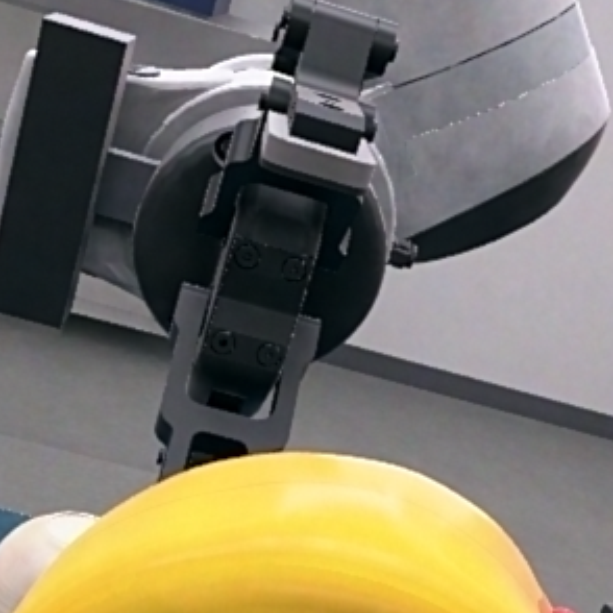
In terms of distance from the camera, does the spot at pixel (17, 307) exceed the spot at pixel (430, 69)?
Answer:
no
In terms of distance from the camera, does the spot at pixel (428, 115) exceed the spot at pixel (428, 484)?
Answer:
yes
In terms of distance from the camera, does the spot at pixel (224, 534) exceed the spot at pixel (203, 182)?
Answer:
no
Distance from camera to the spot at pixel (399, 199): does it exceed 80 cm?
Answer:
no
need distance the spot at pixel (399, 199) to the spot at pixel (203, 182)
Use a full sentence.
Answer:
Taking depth into account, the spot at pixel (399, 199) and the spot at pixel (203, 182) are 13.0 cm apart.
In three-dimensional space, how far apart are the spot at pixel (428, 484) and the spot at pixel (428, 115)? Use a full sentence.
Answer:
A string stretched from the spot at pixel (428, 484) to the spot at pixel (428, 115) would measure 33.9 cm.
